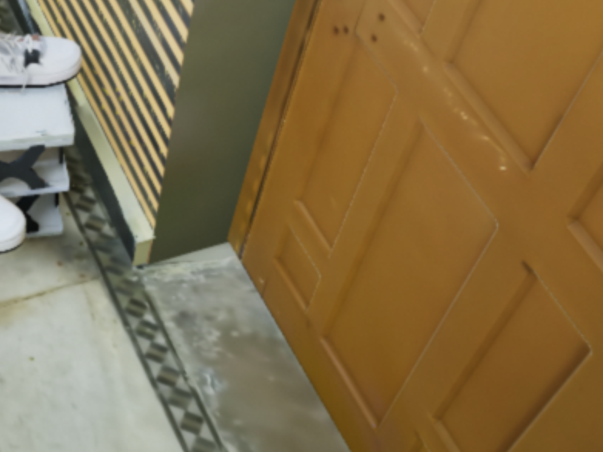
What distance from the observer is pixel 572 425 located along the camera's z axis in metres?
1.454

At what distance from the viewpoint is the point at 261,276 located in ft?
7.285

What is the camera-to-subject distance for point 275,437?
2.082 meters

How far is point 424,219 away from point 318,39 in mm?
359

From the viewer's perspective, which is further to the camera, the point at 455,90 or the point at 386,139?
the point at 386,139

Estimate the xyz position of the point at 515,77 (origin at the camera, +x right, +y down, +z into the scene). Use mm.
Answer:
(277, -192, 1365)

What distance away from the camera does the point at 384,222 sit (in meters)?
1.752

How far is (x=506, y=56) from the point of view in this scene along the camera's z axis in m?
1.369

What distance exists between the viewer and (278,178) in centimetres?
202.3

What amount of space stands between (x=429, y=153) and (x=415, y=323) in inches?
12.58

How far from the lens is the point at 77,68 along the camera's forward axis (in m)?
2.046

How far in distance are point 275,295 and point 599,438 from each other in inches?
35.34

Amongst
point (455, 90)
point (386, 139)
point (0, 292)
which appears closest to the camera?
point (455, 90)

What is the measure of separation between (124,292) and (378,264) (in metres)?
0.638

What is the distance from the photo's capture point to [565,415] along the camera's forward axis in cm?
146.3

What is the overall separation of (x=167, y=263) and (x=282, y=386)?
0.367 m

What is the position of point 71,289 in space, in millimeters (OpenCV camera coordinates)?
(-478, 132, 2168)

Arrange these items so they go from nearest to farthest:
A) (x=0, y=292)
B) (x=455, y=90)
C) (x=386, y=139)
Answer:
(x=455, y=90) < (x=386, y=139) < (x=0, y=292)

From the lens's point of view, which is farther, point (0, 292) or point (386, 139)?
point (0, 292)

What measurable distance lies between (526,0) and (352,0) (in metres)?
0.385

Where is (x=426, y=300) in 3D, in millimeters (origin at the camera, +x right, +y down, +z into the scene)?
(199, 117, 1708)

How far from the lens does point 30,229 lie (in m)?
2.199
